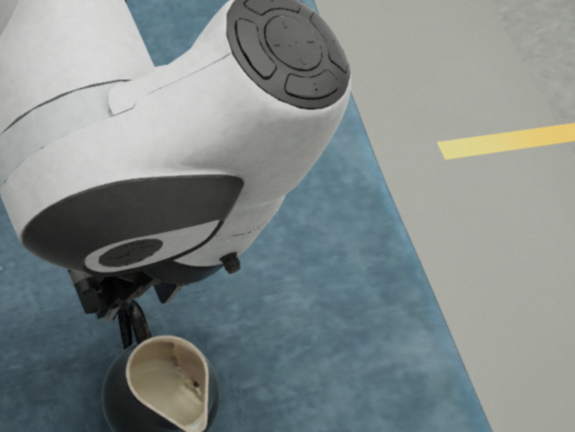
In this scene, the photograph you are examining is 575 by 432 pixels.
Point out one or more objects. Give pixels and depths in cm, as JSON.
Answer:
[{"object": "black pitcher", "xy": [165, 388], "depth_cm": 83.3}]

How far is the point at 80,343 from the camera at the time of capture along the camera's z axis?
2.759ft

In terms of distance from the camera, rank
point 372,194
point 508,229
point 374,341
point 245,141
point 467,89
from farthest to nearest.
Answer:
point 467,89 → point 508,229 → point 372,194 → point 374,341 → point 245,141

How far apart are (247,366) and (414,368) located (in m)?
0.15

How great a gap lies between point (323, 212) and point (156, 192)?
48.1 cm

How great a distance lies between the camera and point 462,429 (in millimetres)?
874

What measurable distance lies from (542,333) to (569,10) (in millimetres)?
803

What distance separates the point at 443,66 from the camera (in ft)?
6.92

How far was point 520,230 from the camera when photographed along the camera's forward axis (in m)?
1.94

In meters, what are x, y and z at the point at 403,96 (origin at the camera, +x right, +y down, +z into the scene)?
(0.227, -0.232, 2.044)

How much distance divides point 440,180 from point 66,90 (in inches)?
59.94

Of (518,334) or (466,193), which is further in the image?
(466,193)

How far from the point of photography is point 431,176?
195.6cm

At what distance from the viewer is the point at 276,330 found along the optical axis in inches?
34.84

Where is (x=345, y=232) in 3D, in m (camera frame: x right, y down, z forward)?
(0.053, 0.015, 0.952)

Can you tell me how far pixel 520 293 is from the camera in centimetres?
186.2

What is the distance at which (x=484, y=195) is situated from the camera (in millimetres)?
1960

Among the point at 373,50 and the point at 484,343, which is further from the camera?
the point at 373,50
